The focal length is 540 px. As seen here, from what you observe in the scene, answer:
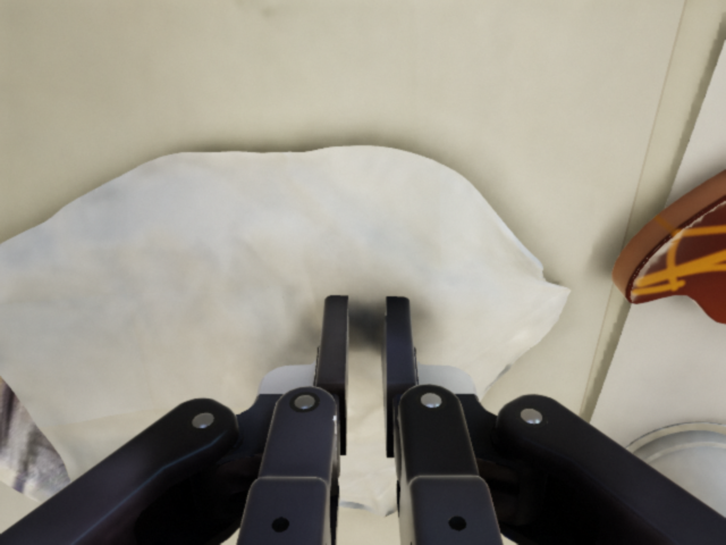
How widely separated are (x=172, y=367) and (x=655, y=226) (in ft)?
0.45

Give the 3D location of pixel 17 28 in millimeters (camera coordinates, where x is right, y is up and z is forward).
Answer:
(-79, 56, 124)

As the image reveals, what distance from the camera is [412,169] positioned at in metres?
0.13

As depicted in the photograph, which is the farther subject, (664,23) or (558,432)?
(664,23)

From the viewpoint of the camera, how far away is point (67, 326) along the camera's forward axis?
14.2cm

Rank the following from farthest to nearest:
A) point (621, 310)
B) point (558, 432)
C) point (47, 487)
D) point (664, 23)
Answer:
point (47, 487)
point (621, 310)
point (664, 23)
point (558, 432)

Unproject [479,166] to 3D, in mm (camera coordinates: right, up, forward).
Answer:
(31, 28, 142)

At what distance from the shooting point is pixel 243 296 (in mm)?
140

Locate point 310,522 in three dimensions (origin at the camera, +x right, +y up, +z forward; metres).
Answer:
(-0.007, -0.035, 0.076)

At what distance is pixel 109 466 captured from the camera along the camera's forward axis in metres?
0.09

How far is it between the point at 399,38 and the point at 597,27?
0.05m

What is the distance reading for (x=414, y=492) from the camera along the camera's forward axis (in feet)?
0.27

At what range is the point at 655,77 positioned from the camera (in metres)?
0.13

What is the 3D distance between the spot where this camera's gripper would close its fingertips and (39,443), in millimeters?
145

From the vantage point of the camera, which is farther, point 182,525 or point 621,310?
point 621,310

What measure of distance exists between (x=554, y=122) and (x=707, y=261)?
0.179 ft

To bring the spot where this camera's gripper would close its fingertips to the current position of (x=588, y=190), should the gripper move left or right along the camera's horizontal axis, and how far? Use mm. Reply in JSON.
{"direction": "right", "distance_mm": 60}

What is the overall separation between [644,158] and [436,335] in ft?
0.24

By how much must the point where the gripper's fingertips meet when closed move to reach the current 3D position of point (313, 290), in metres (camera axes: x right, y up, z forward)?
(-0.014, 0.011, -0.008)

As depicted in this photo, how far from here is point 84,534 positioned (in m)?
0.08

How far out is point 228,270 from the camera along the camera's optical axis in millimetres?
136

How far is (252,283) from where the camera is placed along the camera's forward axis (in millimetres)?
140

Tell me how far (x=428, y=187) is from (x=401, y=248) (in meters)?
0.02

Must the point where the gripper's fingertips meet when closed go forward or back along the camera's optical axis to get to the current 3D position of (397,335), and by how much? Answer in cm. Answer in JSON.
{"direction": "back", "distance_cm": 2.4}

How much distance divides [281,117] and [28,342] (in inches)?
3.48

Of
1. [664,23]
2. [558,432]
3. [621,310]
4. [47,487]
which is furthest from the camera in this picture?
[47,487]

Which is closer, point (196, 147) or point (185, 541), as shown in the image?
point (185, 541)
